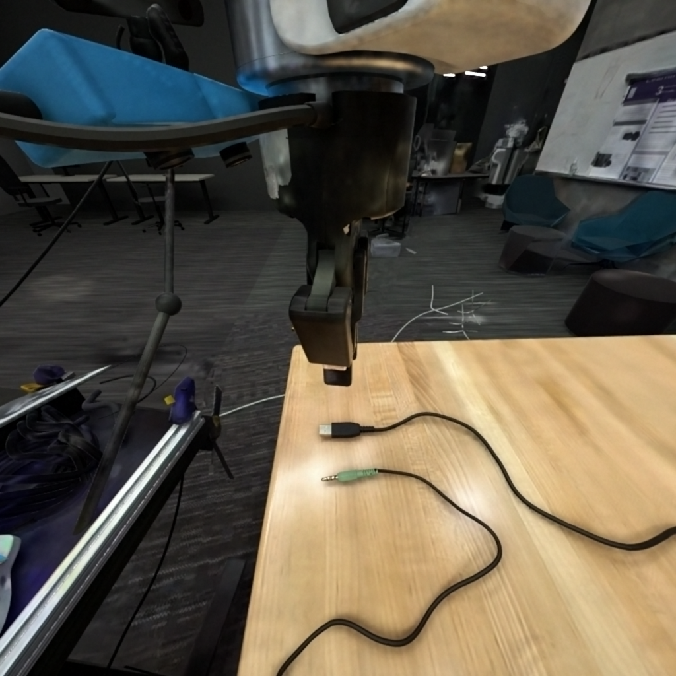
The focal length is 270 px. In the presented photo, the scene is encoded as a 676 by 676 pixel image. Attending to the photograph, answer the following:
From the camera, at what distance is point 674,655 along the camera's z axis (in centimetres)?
16.0

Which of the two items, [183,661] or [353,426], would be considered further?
[183,661]

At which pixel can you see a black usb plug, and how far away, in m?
(351, 432), 0.276 m

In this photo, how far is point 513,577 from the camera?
18.9 cm

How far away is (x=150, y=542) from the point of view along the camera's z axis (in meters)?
1.015

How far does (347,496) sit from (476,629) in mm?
112

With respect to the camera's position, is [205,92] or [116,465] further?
[116,465]

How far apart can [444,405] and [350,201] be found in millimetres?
265

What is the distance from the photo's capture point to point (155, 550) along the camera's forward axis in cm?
99.7

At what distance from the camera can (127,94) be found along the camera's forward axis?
8.9 centimetres

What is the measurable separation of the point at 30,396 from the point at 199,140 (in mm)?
550

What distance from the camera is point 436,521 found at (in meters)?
0.218

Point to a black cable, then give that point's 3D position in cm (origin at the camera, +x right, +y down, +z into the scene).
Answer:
(366, 634), at (1.7, 17.7, 16.2)

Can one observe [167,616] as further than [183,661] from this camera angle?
Yes

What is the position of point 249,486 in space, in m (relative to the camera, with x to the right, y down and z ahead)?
(-0.383, 0.648, 1.179)

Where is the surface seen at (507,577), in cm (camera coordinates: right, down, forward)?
(11.8, 16.7, 18.9)

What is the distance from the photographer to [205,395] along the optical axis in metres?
1.608

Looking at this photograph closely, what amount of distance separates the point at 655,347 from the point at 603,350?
0.080 meters

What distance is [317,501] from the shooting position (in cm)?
23.1
